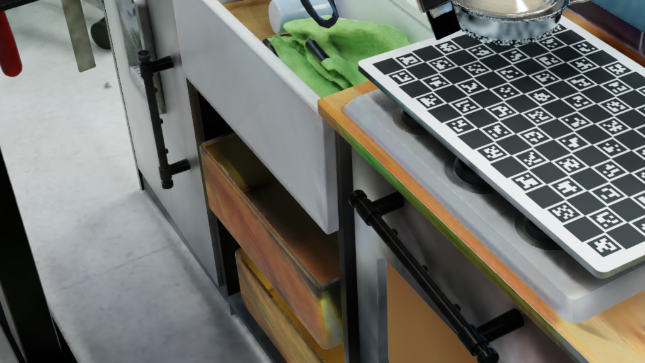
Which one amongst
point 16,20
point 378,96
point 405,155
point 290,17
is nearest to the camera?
point 405,155

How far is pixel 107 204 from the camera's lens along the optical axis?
1.707 m

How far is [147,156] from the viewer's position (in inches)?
63.06

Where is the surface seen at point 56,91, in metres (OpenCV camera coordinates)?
(-0.506, -0.171, 1.974)

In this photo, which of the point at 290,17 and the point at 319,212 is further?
the point at 290,17

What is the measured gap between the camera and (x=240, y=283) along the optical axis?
4.672 feet

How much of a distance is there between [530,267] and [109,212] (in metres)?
1.089

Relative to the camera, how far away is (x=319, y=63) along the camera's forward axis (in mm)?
1089

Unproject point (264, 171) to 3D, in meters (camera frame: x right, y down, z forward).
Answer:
(-0.075, -0.013, 1.354)

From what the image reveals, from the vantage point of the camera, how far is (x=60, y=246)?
1633 millimetres

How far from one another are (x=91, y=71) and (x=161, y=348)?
2.483 feet

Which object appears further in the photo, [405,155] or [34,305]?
[34,305]

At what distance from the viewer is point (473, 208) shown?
76.6cm

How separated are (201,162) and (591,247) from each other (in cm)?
73.2

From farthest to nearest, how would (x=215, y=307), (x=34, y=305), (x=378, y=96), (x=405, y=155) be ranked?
(x=215, y=307), (x=34, y=305), (x=378, y=96), (x=405, y=155)

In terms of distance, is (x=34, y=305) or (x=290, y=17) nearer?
(x=290, y=17)

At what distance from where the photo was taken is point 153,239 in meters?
1.634

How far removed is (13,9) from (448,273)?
64.20 inches

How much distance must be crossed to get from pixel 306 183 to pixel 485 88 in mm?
237

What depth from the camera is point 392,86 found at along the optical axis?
32.95 inches

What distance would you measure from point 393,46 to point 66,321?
0.727 metres

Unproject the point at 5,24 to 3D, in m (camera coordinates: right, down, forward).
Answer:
(-0.302, -0.150, 0.993)

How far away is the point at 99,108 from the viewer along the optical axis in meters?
1.923
